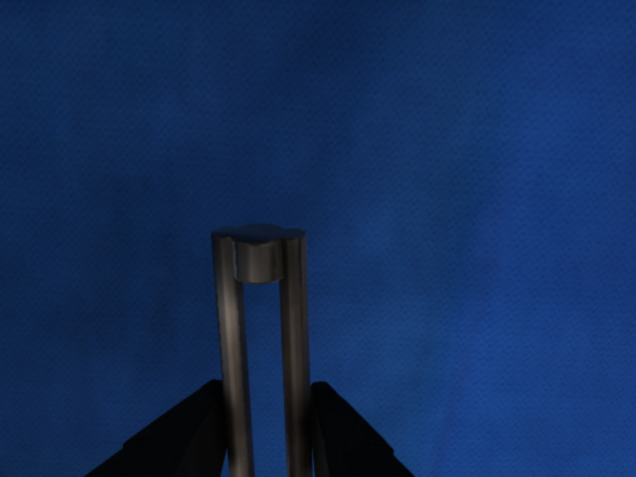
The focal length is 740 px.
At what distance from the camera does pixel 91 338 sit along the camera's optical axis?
203 mm

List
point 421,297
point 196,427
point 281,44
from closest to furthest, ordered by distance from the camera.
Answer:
1. point 196,427
2. point 281,44
3. point 421,297

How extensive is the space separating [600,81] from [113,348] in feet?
0.474

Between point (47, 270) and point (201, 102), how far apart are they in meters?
0.062

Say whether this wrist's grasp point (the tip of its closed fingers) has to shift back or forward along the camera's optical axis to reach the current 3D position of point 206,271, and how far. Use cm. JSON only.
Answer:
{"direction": "forward", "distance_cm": 4.0}

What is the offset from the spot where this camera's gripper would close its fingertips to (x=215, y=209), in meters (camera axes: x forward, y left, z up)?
(0.034, 0.016, 0.045)

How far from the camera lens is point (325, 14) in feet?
0.571

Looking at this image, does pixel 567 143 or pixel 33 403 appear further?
pixel 33 403

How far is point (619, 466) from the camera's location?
0.221 meters

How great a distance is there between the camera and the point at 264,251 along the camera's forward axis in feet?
0.434

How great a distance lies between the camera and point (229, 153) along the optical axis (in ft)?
0.609

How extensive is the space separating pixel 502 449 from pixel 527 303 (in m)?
0.048

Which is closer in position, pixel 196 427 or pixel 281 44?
pixel 196 427

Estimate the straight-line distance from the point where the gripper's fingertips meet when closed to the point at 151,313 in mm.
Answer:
59

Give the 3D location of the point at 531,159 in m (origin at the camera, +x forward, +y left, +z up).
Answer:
(0.187, -0.054, 0.020)

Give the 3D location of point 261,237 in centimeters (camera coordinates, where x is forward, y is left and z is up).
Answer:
(13.4, 1.0, 0.0)

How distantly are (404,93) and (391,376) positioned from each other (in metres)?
0.079

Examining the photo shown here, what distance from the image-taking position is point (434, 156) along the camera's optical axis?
0.612 ft

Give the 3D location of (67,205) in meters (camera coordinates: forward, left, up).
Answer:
(0.190, 0.064, 0.009)

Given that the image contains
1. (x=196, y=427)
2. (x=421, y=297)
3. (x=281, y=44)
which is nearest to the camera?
(x=196, y=427)

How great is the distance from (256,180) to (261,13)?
41 mm

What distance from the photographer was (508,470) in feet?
0.725

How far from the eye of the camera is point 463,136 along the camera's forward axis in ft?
0.607

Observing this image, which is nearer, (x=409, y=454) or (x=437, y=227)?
(x=437, y=227)

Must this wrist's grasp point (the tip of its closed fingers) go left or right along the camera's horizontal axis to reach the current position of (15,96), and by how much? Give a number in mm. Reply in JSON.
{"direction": "left", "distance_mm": 63}

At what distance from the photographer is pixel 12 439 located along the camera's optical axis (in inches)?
8.45

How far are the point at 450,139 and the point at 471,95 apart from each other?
12 millimetres
